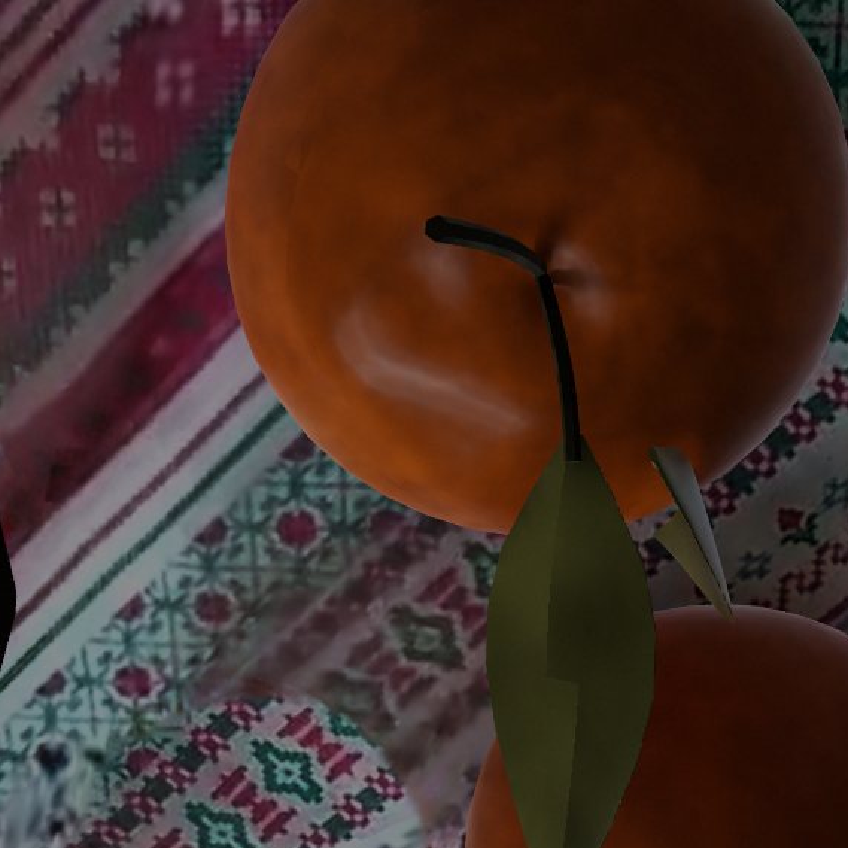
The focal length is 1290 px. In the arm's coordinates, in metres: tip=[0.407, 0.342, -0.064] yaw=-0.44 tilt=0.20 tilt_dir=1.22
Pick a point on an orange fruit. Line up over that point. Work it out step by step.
Orange fruit: at (605, 331)
Spot straight below the gripper: (530, 417)
Gap right in the image ~ 0.007 m
Gap up in the image ~ 0.009 m
Image right, in the arm's axes = (cos(yaw), sin(yaw)) = (cos(-0.44), sin(-0.44)) = (0.905, -0.426)
Image up, in the arm's axes = (-sin(yaw), cos(yaw)) = (0.426, 0.905)
Move = gap right * image right + gap up * image up = 0.007 * (0.905, -0.426) + 0.009 * (0.426, 0.905) = (0.010, 0.005) m
New position = tip + move = (0.407, 0.342) + (0.010, 0.005) = (0.417, 0.347) m
Length of the move = sqrt(0.010**2 + 0.005**2) = 0.011 m
Already lined up (within 0.02 m)? 0.011 < 0.02, so yes
